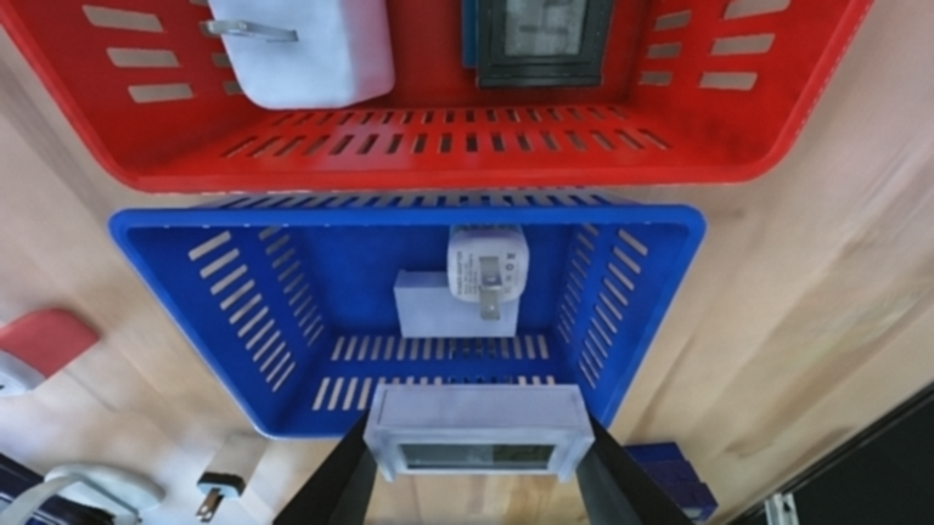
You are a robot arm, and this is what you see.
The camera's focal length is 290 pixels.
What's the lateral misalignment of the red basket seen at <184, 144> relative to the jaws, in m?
Left by 0.078 meters.
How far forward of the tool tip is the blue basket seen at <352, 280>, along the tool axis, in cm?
6.9 centimeters.
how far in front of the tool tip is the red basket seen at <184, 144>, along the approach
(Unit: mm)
18 millimeters.
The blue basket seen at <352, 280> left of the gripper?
Yes.
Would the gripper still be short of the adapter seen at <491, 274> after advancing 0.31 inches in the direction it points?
Yes.
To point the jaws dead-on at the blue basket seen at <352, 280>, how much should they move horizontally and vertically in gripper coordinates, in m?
Left by 0.062 meters; up by 0.015 meters.
